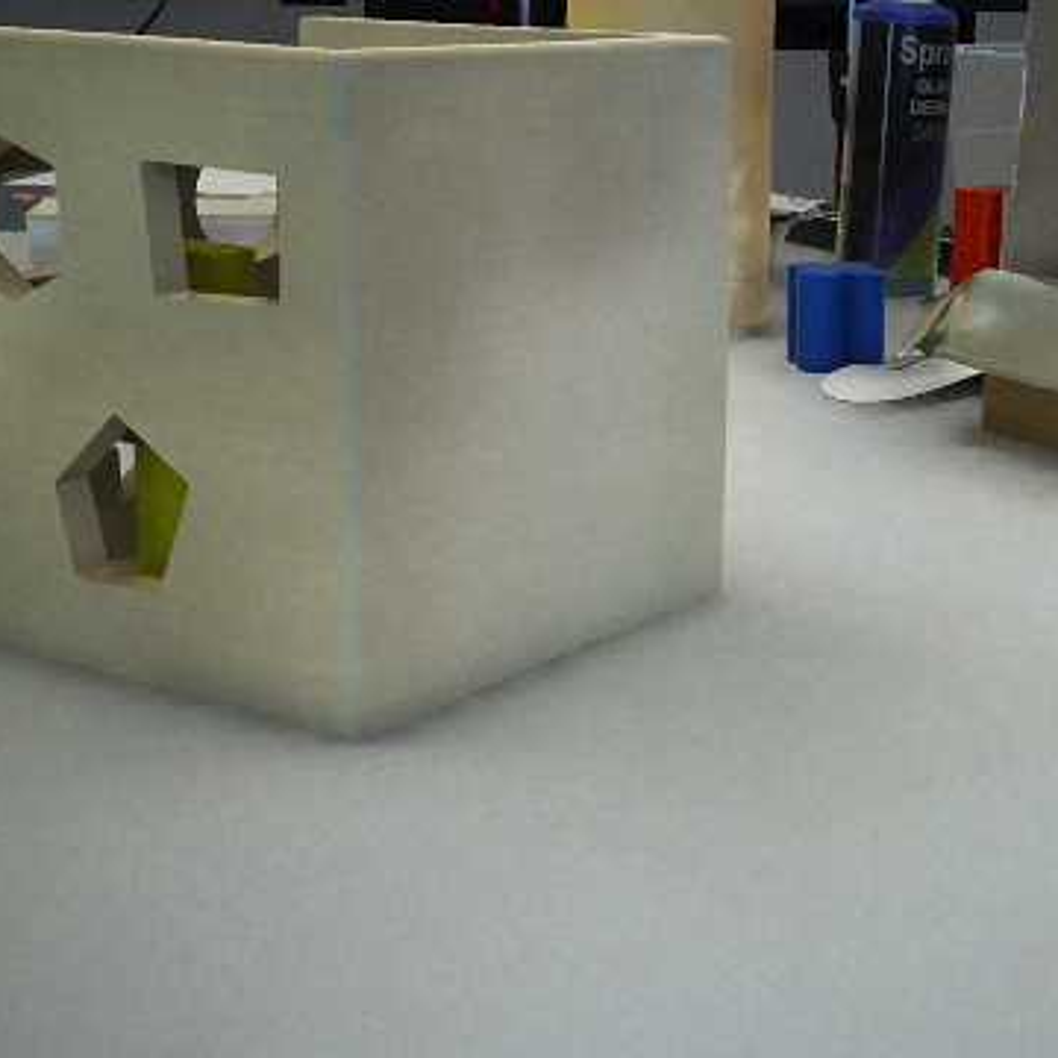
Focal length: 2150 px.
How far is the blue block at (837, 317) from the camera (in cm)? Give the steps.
Physical size ~ 4.1 cm
Edges: (788, 317), (883, 317)
Apparent size = 883 - 788 = 95 px
Depth = focal length * physical size / apparent size = 2150 * 4.1 / 95 = 92.8 cm
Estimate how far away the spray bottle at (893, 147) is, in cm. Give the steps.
Physical size ~ 4.9 cm
Edges: (843, 144), (945, 152)
Apparent size = sqrt((945 - 843)**2 + (152 - 144)**2) = 102 px
Depth = focal length * physical size / apparent size = 2150 * 4.9 / 102 = 103.3 cm
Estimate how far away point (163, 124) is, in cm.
44.2
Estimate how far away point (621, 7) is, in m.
0.896
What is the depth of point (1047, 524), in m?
0.639
